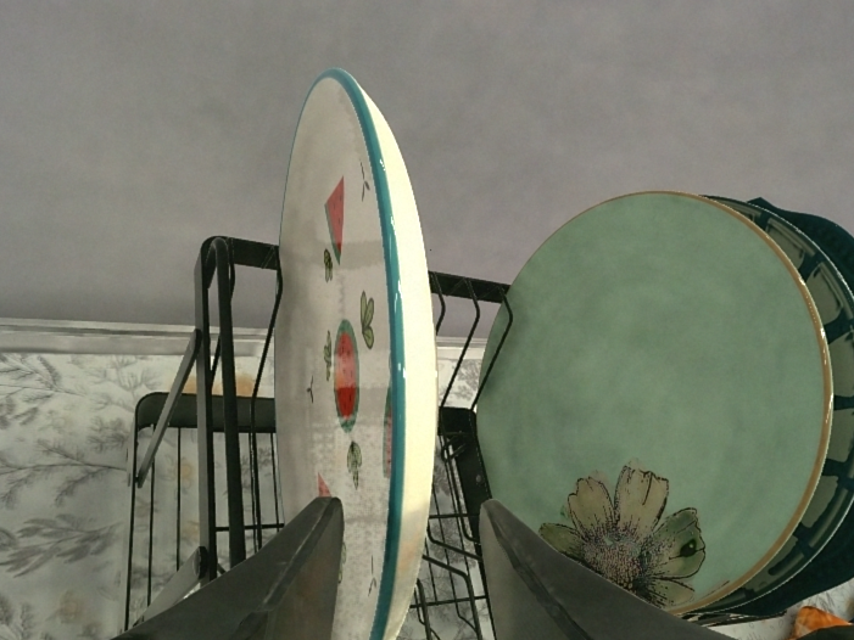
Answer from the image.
How far must the end effector move forward until its tips are level with the black dish rack at (246, 413), in centimeters? Just the number. -> 24.2
Does the black dish rack at (246, 413) appear on the left or right relative to the tool tip? -> left
The gripper needs to line up with pixel (685, 253); what side-to-side move does that take, in centimeters? Just the number. Positive means right. -> 12.9
Lateral shift needed to align the end effector with pixel (428, 403), in centimeters? Just the number. Count right as positive. -> 0.6
Is the target, pixel (317, 104), left or right of where the fingers are? -> left
How far is it, along the gripper's heading, from the fingertips to pixel (317, 104), in centimeters? Just the number. -> 13.8
Give the along-axis distance from the fingertip plane to pixel (428, 403). I need it in centimeters. Just the number. -> 1.2
How much more forward travel do the fingers need to be level with pixel (685, 253), in centimeters? Just the number. -> 15.1
